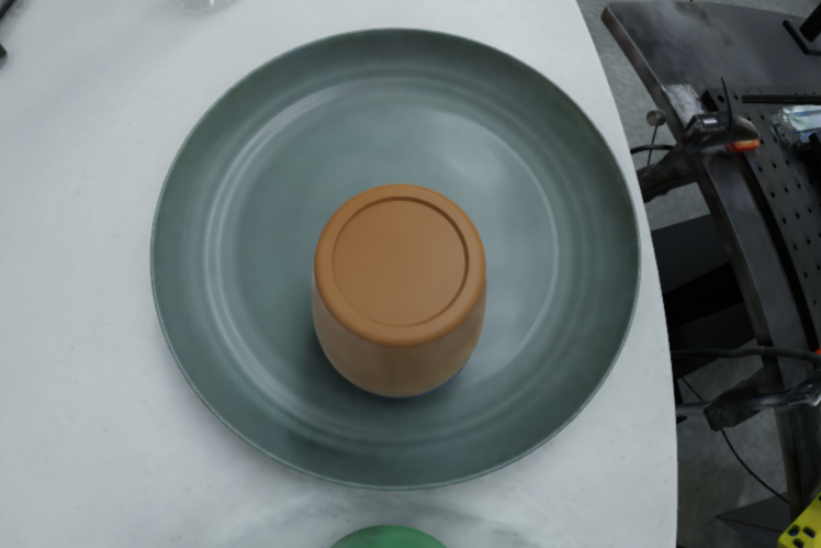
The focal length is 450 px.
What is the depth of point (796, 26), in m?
0.376
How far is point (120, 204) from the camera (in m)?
0.248
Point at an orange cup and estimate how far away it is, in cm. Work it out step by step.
Position in the image: (371, 279)
Edges: (311, 289), (486, 289)
Size in the image = 486 - 311 = 175 px
Physical size ≈ 5.1 cm
Depth = focal length * physical size / size in the image = 450 * 5.1 / 175 = 13.1 cm
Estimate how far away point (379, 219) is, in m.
0.134
